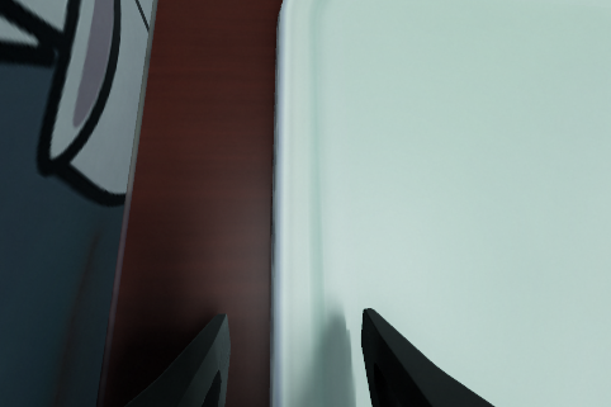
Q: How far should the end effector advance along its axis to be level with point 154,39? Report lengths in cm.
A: ~9.6cm
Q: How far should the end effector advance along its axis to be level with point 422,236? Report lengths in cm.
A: ~3.4cm
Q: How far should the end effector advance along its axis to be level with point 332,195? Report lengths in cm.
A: ~4.4cm
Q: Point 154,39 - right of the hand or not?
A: No
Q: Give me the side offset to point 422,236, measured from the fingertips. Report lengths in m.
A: 0.052m right
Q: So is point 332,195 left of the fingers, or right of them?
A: Right
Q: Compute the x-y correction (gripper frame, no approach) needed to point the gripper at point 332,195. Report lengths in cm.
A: 1.7cm right, then 2.5cm up
